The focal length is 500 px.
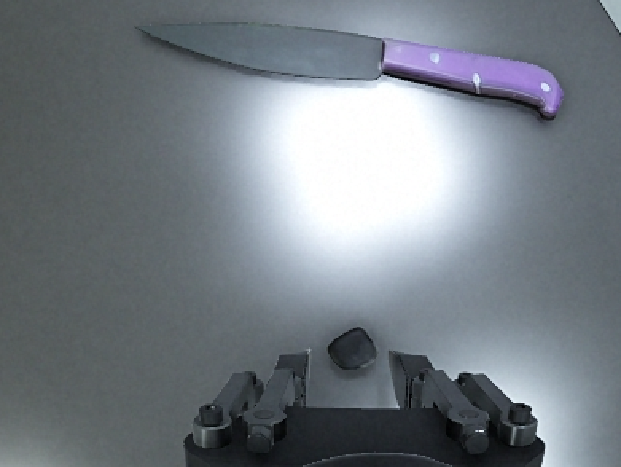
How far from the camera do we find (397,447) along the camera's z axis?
0.369ft

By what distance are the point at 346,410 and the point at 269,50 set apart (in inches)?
8.87

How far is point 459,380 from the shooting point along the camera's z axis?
6.11 inches

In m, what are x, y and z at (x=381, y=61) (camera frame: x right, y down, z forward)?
(0.040, -0.102, 0.279)

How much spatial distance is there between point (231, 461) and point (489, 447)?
6.3 centimetres

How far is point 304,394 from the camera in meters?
0.173

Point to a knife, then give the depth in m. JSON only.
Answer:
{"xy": [433, 70], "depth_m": 0.275}

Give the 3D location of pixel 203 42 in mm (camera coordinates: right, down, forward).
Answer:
(-68, -120, 293)

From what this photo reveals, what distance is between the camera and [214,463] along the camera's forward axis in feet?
0.341

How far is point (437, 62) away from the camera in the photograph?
277 mm

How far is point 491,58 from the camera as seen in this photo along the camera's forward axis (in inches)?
10.91

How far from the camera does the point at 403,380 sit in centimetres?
17.7

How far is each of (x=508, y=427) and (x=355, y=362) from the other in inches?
5.22

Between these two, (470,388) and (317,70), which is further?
(317,70)

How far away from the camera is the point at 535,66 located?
0.904ft

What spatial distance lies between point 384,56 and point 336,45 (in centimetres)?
3.1
